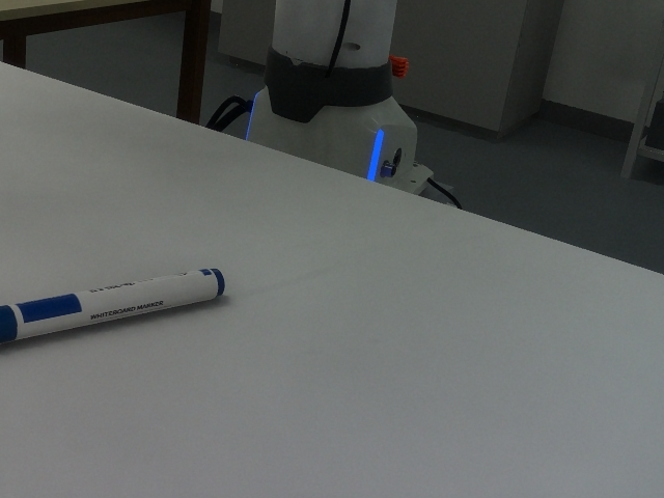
distance camera to point column 601, row 368 - 51 cm
camera range gap point column 64, row 84 over point column 536, row 438 - 38 cm
depth reading for point column 172, row 273 - 54 cm
point column 281, row 87 camera distance - 93 cm
point-to-point distance point column 172, row 273–point column 218, row 203 - 11 cm
